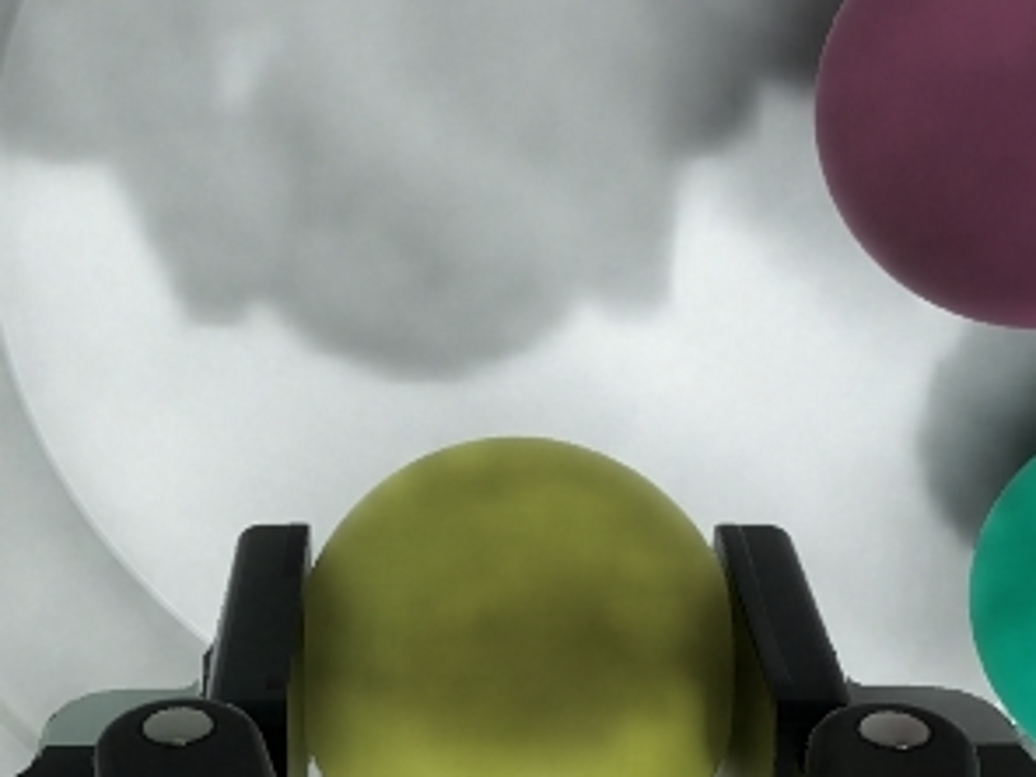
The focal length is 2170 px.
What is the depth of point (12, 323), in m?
0.230
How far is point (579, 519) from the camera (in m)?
0.180
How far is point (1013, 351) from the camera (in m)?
0.235
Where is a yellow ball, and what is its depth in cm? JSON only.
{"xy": [537, 645], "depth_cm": 17.4}
